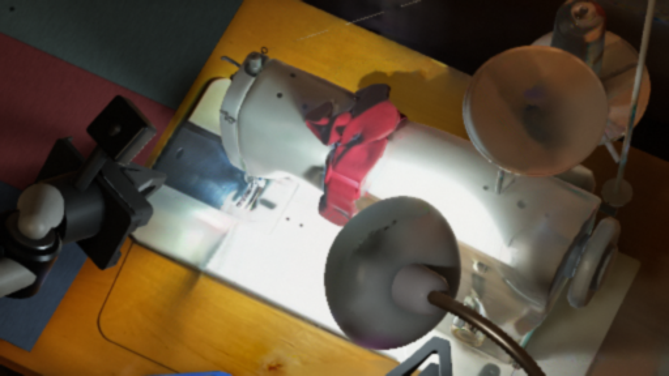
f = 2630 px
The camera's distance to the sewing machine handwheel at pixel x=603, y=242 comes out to 2.1m.
